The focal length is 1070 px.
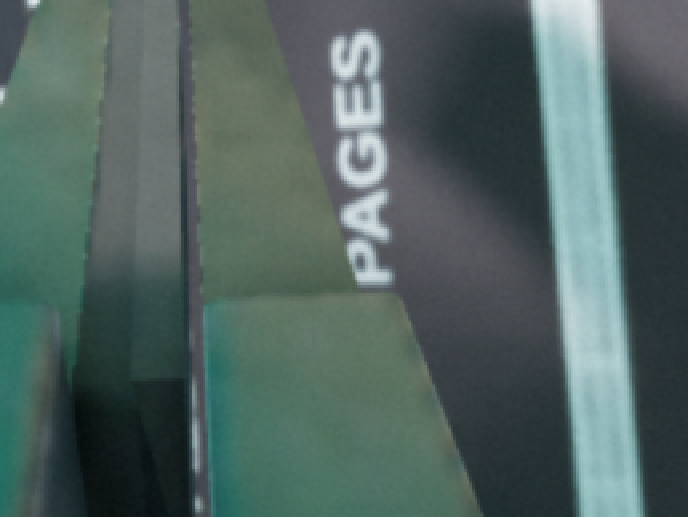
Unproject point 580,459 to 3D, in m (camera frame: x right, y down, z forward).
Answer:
(0.024, 0.021, 0.119)

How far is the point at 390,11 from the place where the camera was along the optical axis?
0.12 m

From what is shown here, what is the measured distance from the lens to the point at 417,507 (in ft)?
0.10

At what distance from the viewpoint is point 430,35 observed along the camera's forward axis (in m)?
0.12

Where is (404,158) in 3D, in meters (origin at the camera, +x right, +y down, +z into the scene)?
(0.006, -0.011, 0.125)

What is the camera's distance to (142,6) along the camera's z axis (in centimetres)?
6.6

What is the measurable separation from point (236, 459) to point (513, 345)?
93mm

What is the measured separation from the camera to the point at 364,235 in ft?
0.42

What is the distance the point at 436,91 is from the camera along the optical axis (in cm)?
12.3

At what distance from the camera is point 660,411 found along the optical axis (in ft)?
0.38

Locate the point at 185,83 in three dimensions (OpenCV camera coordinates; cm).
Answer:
(-2.1, -2.3, 13.7)

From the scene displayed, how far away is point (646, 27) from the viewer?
0.373ft

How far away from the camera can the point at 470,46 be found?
12.1 centimetres
